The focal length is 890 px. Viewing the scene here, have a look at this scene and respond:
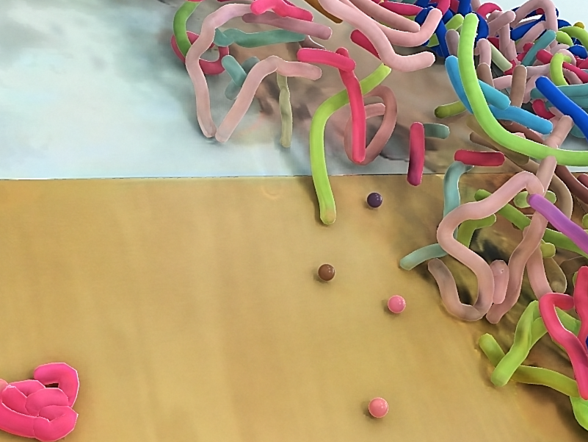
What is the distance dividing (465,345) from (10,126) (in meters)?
0.215

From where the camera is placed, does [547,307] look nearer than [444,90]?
Yes

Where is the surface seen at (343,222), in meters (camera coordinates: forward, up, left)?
(0.398, -0.001, -0.022)

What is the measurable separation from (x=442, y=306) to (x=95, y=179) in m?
0.157

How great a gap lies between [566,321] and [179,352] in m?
0.154

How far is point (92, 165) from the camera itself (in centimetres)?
38.4

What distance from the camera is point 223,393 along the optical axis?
12.63 inches

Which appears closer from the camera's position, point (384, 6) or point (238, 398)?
point (238, 398)

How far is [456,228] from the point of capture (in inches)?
15.01

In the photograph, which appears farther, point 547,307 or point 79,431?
point 547,307

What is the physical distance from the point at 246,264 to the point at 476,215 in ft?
0.317

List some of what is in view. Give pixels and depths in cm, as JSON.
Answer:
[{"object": "pink coiled strand", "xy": [16, 398], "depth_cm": 29.2}]

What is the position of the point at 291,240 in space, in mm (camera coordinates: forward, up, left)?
(382, -8, 1)

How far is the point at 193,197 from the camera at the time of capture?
1.265ft

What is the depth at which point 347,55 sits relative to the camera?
0.419 m

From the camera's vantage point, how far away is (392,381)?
0.343 meters

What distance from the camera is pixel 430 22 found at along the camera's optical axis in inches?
15.81

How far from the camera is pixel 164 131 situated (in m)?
0.410
